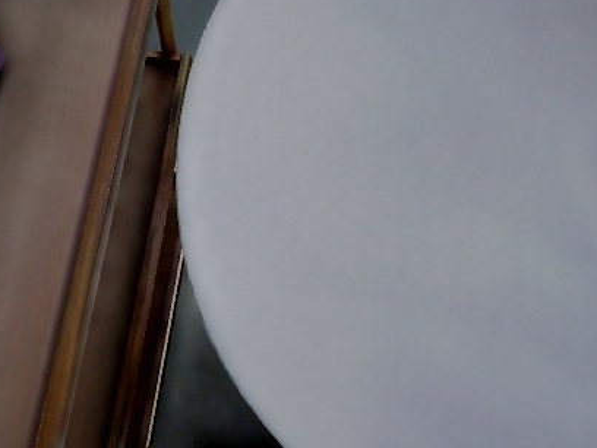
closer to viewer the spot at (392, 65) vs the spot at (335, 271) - the spot at (335, 271)
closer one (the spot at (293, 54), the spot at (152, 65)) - the spot at (293, 54)
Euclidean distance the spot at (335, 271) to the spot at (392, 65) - 5.5in
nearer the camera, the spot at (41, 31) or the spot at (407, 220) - the spot at (407, 220)
